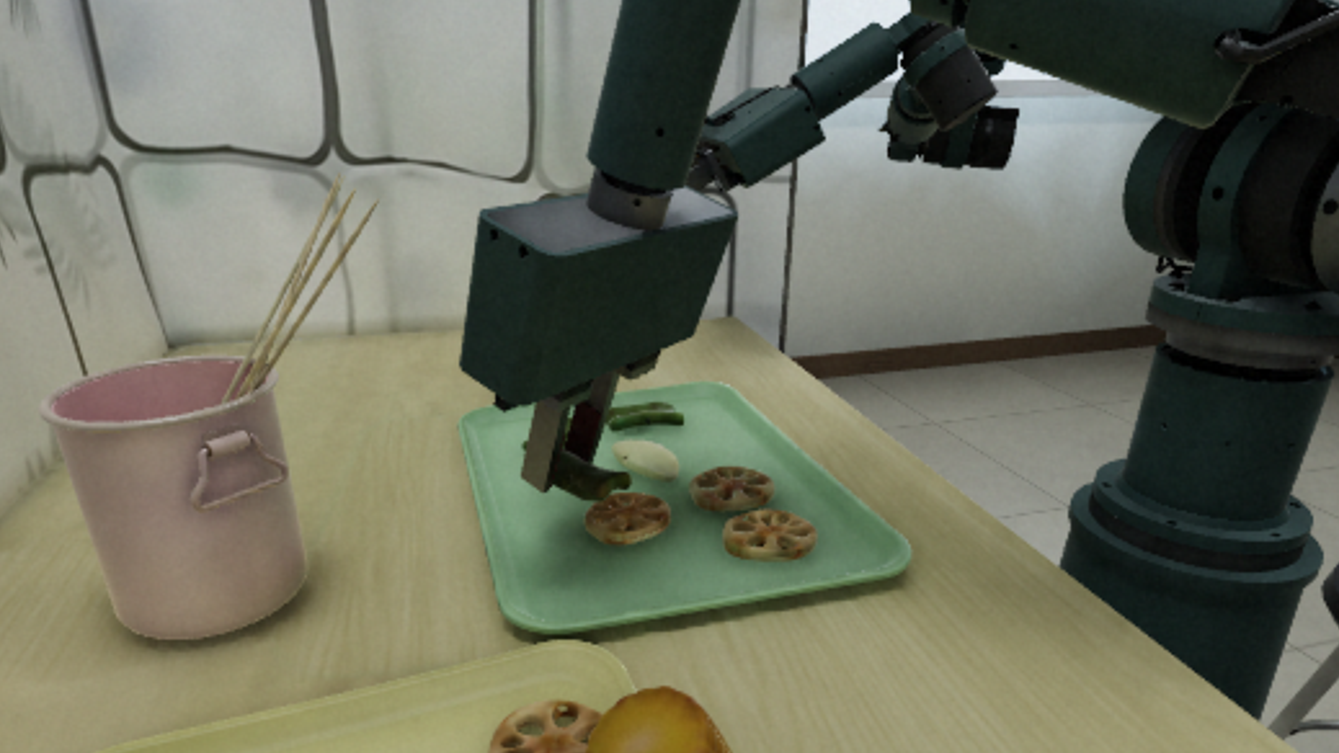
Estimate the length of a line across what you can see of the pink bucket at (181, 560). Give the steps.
Real size ≈ 14.1 cm
Edges: (153, 361), (197, 639)
Apparent size = √((197 − 153)² + (639 − 361)²) = 281 px
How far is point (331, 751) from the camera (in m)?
0.32
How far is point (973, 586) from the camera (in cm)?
43.1
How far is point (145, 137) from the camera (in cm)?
75.2
